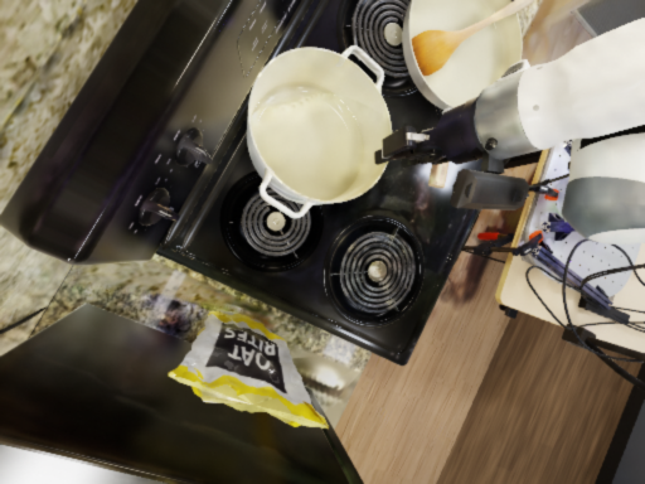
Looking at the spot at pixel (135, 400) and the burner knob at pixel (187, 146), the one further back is the spot at pixel (135, 400).
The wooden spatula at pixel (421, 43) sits 63.6 cm from the camera.
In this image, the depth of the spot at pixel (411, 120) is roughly 67.4 cm.
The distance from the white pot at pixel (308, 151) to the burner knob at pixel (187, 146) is 29.1 cm.
